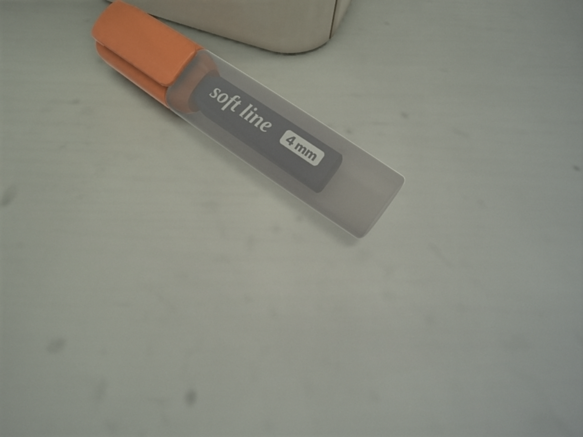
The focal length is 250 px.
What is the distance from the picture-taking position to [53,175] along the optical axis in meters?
0.087

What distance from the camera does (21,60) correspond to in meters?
0.104

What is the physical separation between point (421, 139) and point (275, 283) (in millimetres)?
79

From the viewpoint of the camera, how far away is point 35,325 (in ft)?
0.234

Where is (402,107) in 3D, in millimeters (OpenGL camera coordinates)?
(46, 46, -103)

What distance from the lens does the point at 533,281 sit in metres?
0.081

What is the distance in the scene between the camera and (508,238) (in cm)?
8.5

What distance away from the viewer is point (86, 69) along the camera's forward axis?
10.4 centimetres

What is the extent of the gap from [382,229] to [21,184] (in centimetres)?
12.5

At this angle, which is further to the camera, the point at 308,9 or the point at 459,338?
the point at 308,9

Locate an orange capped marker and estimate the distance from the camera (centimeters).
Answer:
(268, 146), 7.6 centimeters

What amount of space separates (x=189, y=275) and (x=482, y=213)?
10.2 centimetres

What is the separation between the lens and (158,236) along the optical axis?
0.266 feet

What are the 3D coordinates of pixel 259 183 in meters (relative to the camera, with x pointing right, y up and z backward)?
(-0.012, 0.013, -0.089)

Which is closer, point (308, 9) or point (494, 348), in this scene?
point (494, 348)

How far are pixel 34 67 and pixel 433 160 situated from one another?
6.55 inches

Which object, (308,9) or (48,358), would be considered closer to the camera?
(48,358)

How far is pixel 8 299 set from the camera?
0.240 ft
